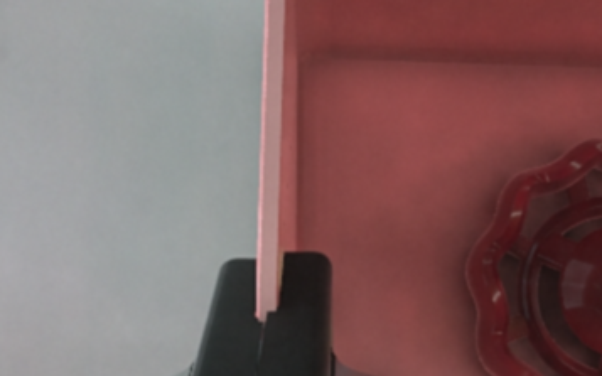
Query: the depth at pixel (360, 309)?
Result: Approximately 16.9 cm.
Query: Checking: how far is pixel (365, 208) from my camera right now?
Result: Around 17.2 cm.
Query: How far is pixel (552, 112) from where the picture was taken?
Result: It's 17.7 cm away.
